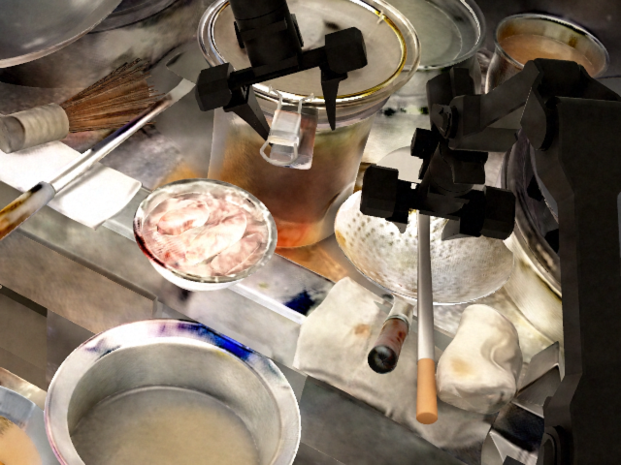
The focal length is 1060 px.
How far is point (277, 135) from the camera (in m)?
0.987
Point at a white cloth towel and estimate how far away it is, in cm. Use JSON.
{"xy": [470, 366], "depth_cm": 115.1}
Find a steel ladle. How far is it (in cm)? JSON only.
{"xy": [428, 368], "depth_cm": 117.7}
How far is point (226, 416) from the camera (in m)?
1.348
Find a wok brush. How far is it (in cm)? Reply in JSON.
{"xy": [89, 105], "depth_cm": 141.6}
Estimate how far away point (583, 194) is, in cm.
87.0
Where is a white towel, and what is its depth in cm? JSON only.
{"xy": [110, 184], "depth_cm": 132.8}
